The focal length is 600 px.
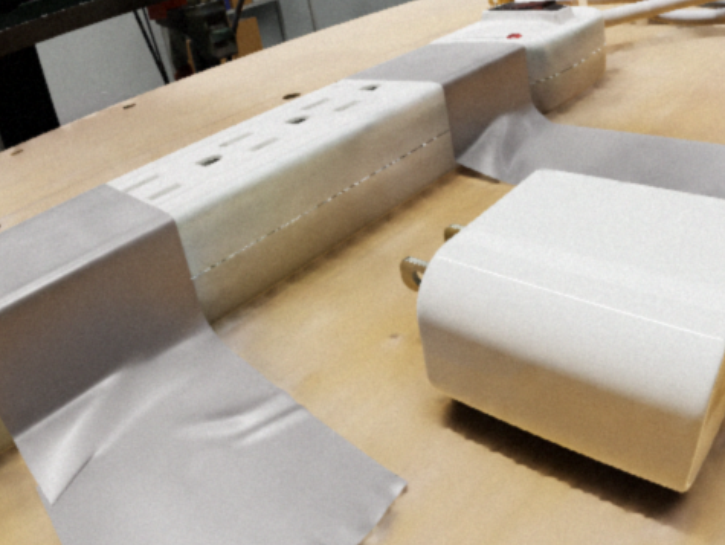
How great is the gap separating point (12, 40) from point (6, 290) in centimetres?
34.2

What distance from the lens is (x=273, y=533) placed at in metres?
0.08

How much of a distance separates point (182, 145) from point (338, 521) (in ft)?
0.68

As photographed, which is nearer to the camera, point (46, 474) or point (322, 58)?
point (46, 474)

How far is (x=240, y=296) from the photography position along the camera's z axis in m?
0.13

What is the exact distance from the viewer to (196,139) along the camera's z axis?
0.25 metres

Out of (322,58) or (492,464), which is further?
(322,58)

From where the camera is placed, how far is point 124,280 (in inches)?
4.19

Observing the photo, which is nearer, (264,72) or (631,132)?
(631,132)

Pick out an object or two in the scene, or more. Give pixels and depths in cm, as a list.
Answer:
- white power strip (293,161): 12.9 cm

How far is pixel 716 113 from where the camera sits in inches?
6.78

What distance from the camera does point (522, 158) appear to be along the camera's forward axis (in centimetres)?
17.2

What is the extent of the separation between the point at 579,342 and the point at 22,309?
3.48 inches

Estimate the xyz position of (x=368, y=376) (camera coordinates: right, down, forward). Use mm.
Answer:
(1, 18, 105)

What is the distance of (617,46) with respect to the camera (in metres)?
0.27

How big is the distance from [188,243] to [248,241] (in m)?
0.01

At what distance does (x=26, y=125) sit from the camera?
56.4cm

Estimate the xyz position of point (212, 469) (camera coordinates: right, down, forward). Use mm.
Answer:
(-24, 32, 91)
